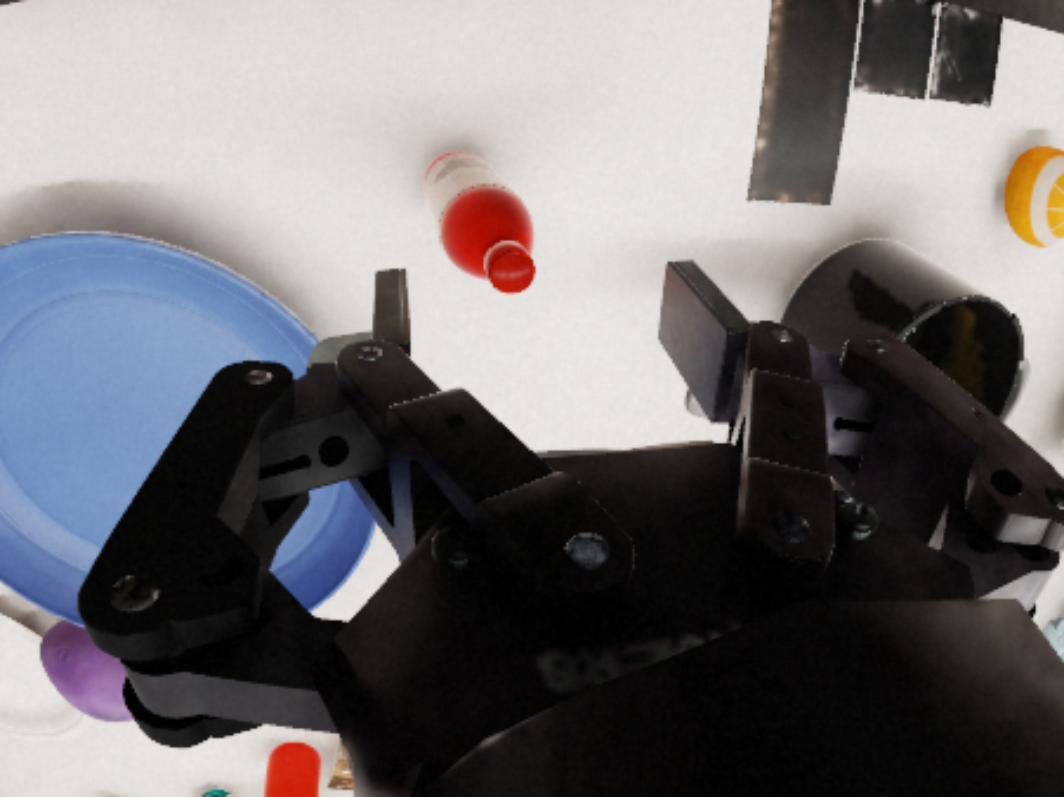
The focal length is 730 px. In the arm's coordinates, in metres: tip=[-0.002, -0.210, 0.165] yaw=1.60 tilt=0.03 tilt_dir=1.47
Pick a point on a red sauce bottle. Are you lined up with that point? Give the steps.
Red sauce bottle: at (475, 225)
Spot straight below the gripper: (467, 144)
Error right in the picture: about -0.006 m
Error up in the picture: about -0.008 m
Picture right, in the arm's axes = (cos(yaw), sin(yaw)) = (cos(1.60), sin(1.60)) = (-0.029, 1.000)
Picture up, in the arm's axes = (-sin(yaw), cos(yaw)) = (-1.000, -0.029)
Move = error right * picture right + error up * picture up = -0.006 * (-0.029, 1.000) + (-0.008) * (-1.000, -0.029) = (0.008, -0.006) m
Target = tip + move = (-0.002, -0.210) + (0.008, -0.006) = (0.006, -0.216) m
Distance to move = sqrt(0.008^2 + (-0.006)^2) = 0.010 m
Lined up (within 0.02 m)? 0.010 < 0.02, so yes
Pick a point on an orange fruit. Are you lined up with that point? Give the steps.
Orange fruit: at (1046, 203)
Spot straight below the gripper: (467, 144)
Error right in the picture: about 0.312 m
Error up in the picture: about -0.009 m
Picture right, in the arm's axes = (cos(yaw), sin(yaw)) = (cos(1.60), sin(1.60)) = (-0.029, 1.000)
Picture up, in the arm's axes = (-sin(yaw), cos(yaw)) = (-1.000, -0.029)
Move = error right * picture right + error up * picture up = 0.312 * (-0.029, 1.000) + (-0.009) * (-1.000, -0.029) = (0.000, 0.312) m
Target = tip + move = (-0.002, -0.210) + (0.000, 0.312) = (-0.002, 0.102) m
Distance to move = sqrt(0.000^2 + 0.312^2) = 0.312 m
Lined up (within 0.02 m)? 0.312 >= 0.02, so no
